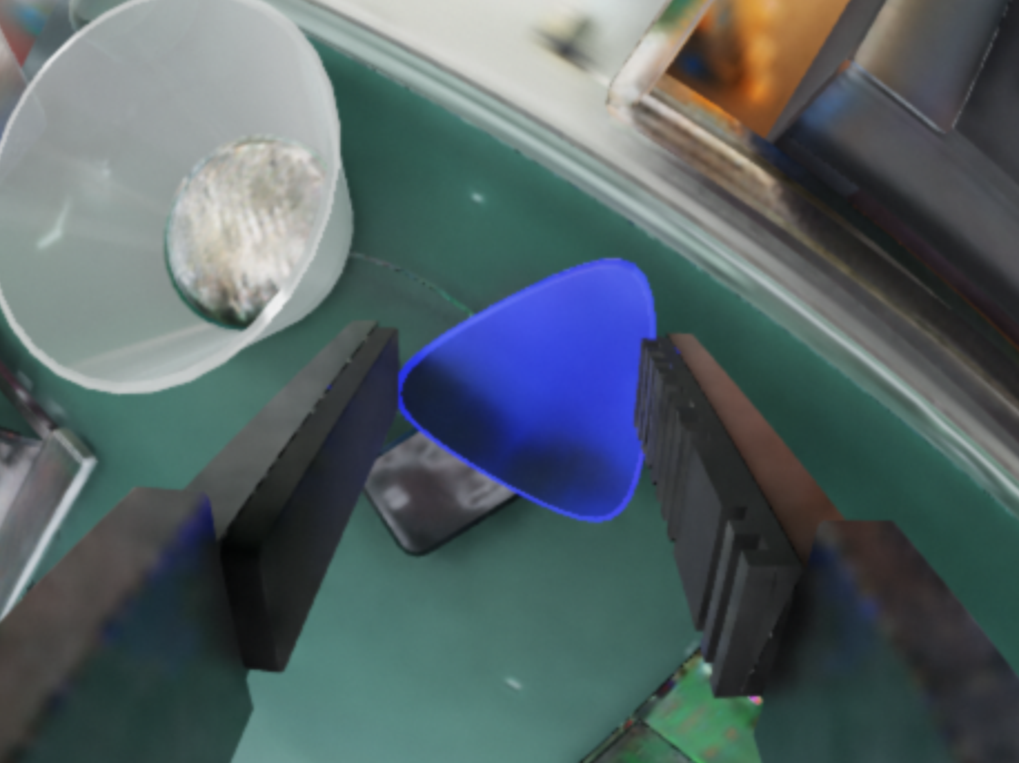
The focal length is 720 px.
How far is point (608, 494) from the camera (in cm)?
10.1
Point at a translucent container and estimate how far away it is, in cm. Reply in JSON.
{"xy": [103, 196], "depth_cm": 14.3}
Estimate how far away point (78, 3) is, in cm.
14.3
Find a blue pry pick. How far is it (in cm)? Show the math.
Position in the image: (564, 370)
Edges: (400, 370), (636, 393)
Size in the image = sqrt((636 - 400)^2 + (393 - 370)^2) = 237 px
Physical size ≈ 3.2 cm
Depth = focal length * physical size / size in the image = 720 * 3.2 / 237 = 9.7 cm
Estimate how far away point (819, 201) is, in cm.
12.0
